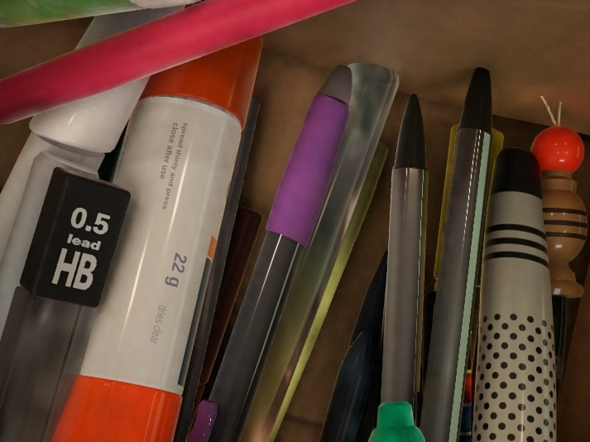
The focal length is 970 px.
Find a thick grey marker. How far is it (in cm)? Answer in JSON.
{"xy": [506, 335], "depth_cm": 21.5}
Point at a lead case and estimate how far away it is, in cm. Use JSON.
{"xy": [50, 359], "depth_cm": 19.1}
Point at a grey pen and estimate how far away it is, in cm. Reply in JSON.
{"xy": [401, 327], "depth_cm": 21.9}
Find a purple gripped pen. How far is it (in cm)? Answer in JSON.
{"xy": [314, 134], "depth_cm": 21.9}
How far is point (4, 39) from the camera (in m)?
0.23
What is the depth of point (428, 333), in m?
0.23
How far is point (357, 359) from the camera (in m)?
0.23
